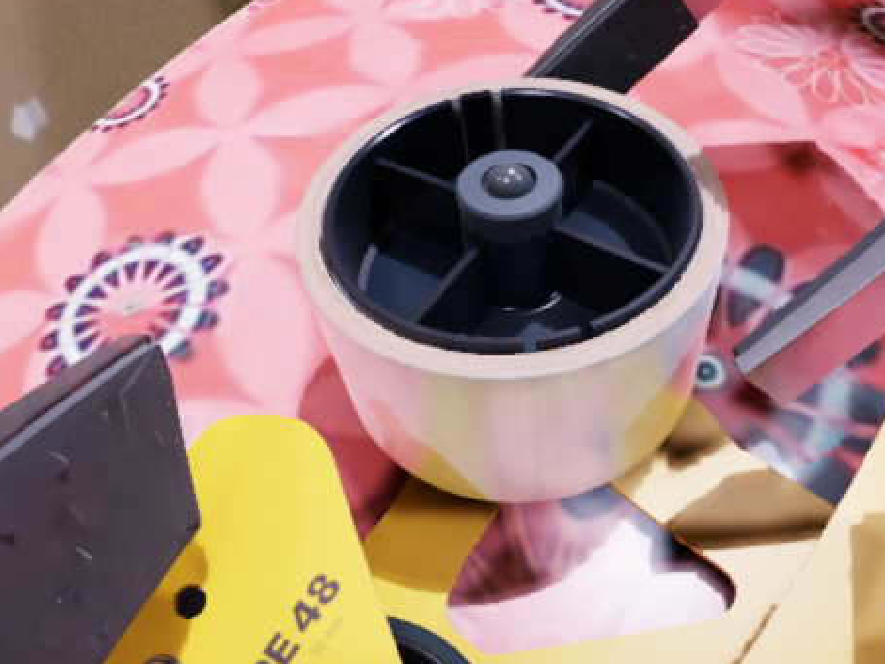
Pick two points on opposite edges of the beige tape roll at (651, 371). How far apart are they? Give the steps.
Actual span: about 8.1 cm
Opposite edges: (294, 235), (706, 333)
Span in the image = sqrt((706 - 294)^2 + (333 - 235)^2) = 423 px
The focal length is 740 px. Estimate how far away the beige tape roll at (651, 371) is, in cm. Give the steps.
Depth = focal length * actual span / span in the image = 740 * 8.1 / 423 = 14.2 cm
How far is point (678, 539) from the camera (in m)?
0.156
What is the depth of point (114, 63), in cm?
52.7
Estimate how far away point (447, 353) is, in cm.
12.1
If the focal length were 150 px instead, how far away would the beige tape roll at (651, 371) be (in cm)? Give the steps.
Depth = focal length * actual span / span in the image = 150 * 8.1 / 423 = 2.9 cm
